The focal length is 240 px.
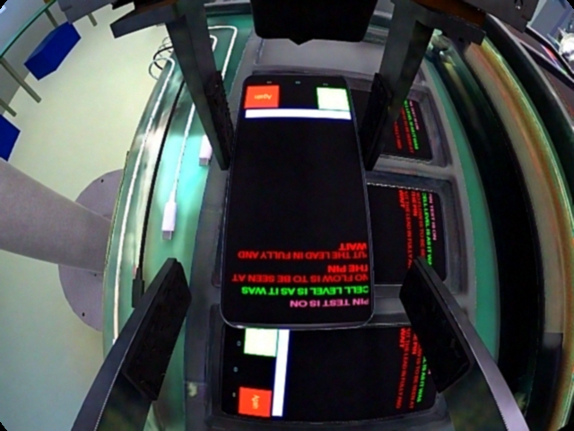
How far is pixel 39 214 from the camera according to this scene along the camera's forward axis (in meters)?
0.283

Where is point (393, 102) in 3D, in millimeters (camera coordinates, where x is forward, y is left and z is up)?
(92, -46, 49)

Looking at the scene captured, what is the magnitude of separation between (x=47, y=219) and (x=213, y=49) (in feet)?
1.402

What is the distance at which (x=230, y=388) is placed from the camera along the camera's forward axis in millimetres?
128

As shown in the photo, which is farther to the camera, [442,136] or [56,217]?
[56,217]

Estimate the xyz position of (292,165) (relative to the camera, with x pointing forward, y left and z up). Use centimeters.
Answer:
(12.7, -0.3, 2.6)

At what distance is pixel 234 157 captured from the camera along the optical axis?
0.129 meters

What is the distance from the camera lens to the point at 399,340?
0.449ft

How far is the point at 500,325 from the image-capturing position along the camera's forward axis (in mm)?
146

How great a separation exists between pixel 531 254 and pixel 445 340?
9.26 inches

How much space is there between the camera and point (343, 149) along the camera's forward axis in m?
0.130

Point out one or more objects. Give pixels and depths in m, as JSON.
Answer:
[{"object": "black cable", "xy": [161, 148], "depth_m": 0.195}, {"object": "white cable plug", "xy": [170, 218], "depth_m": 0.172}]

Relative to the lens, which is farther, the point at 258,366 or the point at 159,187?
the point at 159,187

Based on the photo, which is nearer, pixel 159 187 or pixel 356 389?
pixel 356 389

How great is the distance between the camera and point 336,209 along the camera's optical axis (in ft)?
0.392

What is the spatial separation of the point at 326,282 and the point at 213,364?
104 millimetres

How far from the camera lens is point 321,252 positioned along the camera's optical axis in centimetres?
11.3

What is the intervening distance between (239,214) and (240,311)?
0.154ft
